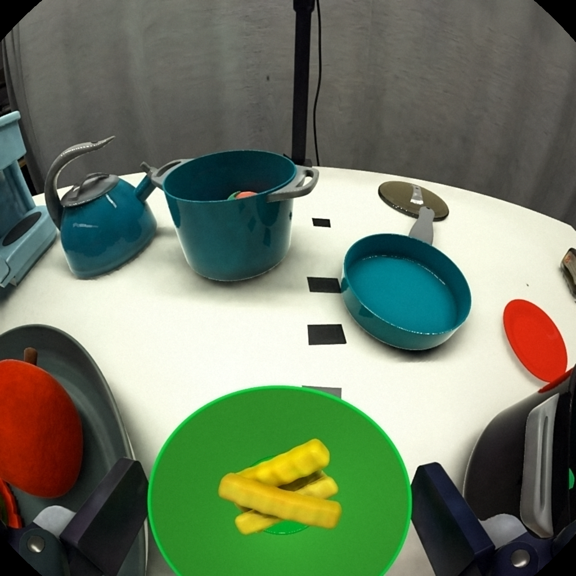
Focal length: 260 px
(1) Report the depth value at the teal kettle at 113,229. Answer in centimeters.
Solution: 21.5 cm
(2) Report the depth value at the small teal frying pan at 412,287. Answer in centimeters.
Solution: 21.7 cm
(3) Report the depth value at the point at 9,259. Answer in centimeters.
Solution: 19.1 cm
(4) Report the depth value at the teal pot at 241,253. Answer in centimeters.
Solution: 19.8 cm
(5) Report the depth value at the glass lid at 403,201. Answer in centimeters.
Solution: 31.4 cm
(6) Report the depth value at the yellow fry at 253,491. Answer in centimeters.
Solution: 8.4 cm
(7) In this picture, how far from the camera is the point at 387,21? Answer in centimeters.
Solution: 42.8 cm
